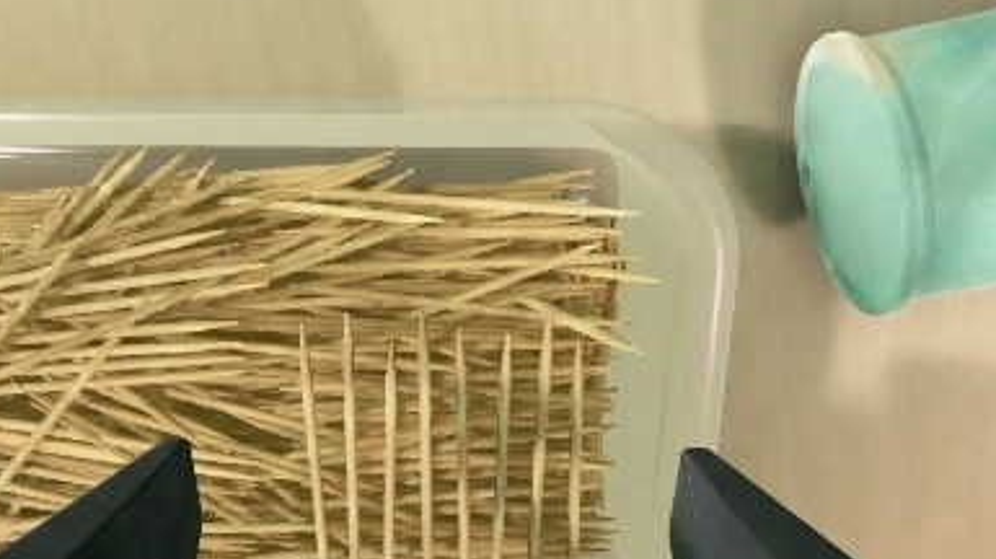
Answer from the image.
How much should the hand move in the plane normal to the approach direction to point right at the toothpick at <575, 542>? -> 26 mm to the right and 50 mm down
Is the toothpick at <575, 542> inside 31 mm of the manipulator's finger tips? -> no
